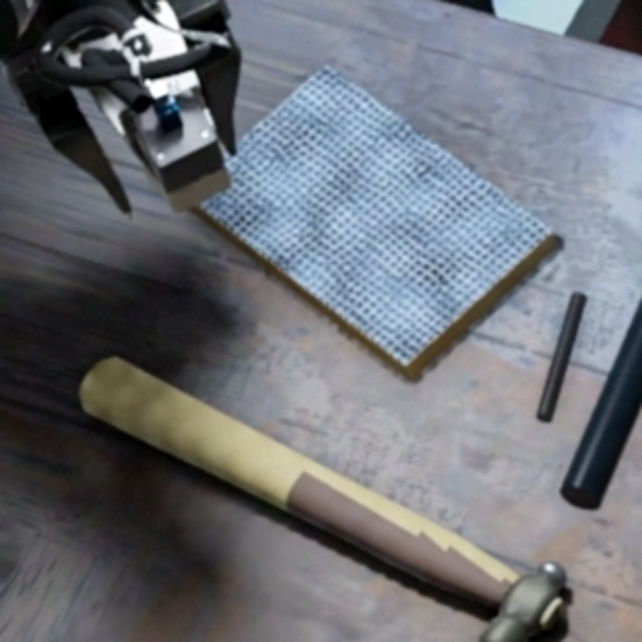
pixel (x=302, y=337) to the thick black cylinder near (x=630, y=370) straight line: 0.17 meters.
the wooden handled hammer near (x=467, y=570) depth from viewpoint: 2.08 meters.
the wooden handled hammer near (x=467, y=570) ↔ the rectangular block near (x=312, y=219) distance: 0.22 meters.
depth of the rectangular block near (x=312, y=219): 2.21 meters.
